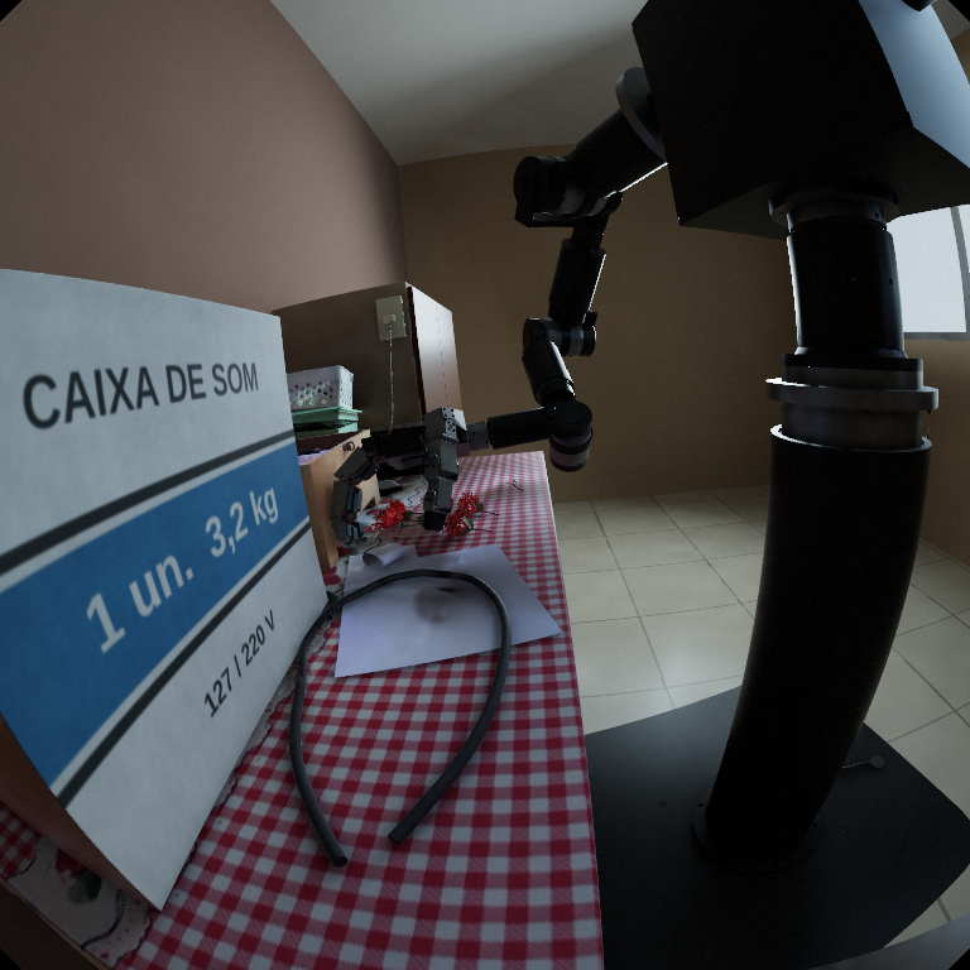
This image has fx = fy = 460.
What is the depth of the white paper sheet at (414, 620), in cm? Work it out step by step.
True span: about 16.3 cm
Opposite edges: (339, 634), (495, 607)
Apparent span = sqrt((495 - 339)^2 + (634 - 607)^2) = 158 px
Depth = focal length * true span / apparent span = 460 * 16.3 / 158 = 47.5 cm
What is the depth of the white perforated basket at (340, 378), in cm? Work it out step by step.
True span: about 8.9 cm
Opposite edges: (318, 368), (323, 410)
Apparent span = sqrt((323 - 318)^2 + (410 - 368)^2) = 42 px
Depth = focal length * true span / apparent span = 460 * 8.9 / 42 = 97.5 cm
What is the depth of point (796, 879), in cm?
33.2
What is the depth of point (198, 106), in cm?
75.5
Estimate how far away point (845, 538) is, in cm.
27.7
